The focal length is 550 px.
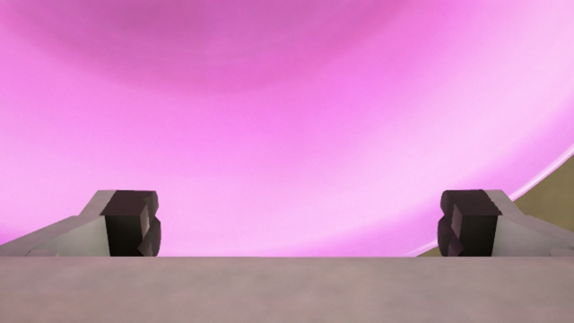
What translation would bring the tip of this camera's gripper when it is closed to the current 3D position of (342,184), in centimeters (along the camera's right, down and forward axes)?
(1.8, -0.5, 6.9)

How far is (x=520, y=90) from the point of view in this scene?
0.212m

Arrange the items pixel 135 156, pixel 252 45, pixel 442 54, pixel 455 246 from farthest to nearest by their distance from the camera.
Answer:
pixel 252 45, pixel 442 54, pixel 135 156, pixel 455 246

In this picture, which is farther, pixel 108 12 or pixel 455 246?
pixel 108 12

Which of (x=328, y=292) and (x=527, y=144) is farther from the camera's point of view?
(x=527, y=144)

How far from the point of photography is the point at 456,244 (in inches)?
5.29

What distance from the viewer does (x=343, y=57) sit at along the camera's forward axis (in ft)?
0.877

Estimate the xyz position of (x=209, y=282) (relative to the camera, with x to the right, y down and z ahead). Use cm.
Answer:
(-1.2, 1.9, 8.6)

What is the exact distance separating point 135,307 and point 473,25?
210 mm

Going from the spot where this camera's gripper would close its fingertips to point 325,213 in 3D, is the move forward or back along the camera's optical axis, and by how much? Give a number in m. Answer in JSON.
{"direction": "forward", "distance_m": 0.055}

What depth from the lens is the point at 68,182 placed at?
7.75 inches

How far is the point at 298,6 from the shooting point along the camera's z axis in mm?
268

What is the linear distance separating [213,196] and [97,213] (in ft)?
0.289

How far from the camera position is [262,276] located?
0.087 metres

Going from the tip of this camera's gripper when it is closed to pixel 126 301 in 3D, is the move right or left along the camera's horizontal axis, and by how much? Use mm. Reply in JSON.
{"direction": "left", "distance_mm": 27}

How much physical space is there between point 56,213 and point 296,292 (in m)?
0.122

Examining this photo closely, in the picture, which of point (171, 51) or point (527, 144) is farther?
point (171, 51)

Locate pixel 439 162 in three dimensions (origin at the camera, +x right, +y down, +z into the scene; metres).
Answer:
(0.058, 0.001, 0.208)

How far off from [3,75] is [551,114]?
20.6cm

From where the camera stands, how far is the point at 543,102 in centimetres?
19.9

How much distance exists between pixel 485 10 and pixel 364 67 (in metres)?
0.058

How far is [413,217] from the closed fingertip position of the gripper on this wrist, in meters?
0.057

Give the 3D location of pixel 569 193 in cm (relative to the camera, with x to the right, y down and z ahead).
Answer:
(35.1, 4.0, 68.3)

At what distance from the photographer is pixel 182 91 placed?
10.13 inches

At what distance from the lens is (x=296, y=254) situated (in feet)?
0.599

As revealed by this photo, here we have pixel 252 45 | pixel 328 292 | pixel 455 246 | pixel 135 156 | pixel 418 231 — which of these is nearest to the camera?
pixel 328 292

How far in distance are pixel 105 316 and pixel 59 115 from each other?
16.2cm
